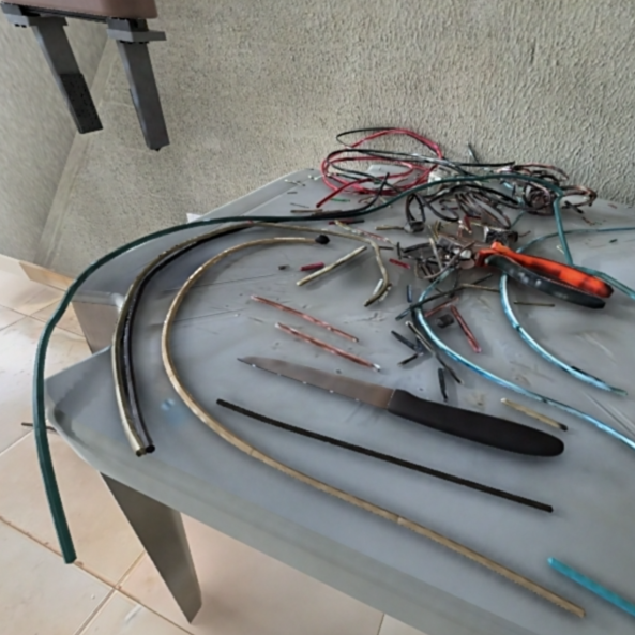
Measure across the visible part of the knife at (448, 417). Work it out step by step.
Actual size ≈ 23.1 cm
Opposite edges: (236, 357), (563, 451)
Apparent size = √((563 - 236)² + (451 - 357)²) = 340 px
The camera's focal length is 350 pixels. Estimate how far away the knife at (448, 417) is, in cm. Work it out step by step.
Depth = focal length · actual size / apparent size = 350 · 23.1 / 340 = 23.8 cm
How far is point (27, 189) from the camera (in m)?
1.205
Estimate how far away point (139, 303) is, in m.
0.322
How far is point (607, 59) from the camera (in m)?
0.517
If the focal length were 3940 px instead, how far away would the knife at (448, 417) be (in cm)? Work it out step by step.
Depth = focal length · actual size / apparent size = 3940 · 23.1 / 340 = 267.7 cm
